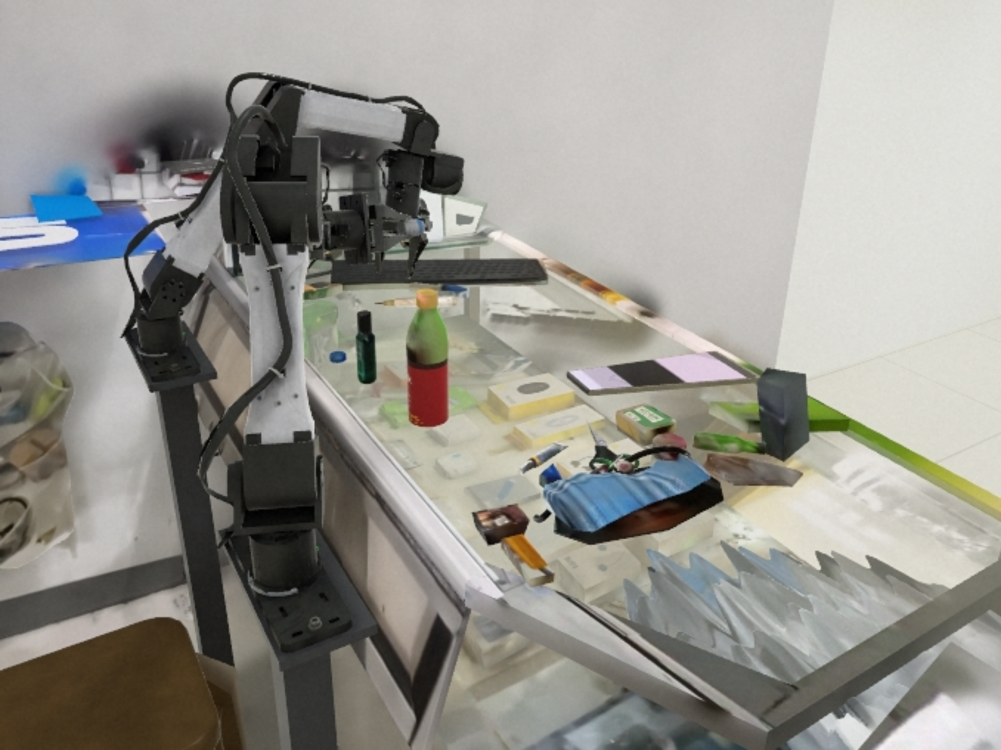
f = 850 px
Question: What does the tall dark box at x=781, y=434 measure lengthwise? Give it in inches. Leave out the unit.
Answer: 4.7

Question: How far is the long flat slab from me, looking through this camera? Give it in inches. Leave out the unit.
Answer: 53.7

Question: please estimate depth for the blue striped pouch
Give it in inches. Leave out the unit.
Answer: 38.3

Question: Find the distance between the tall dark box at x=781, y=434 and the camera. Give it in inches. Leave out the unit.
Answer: 44.5

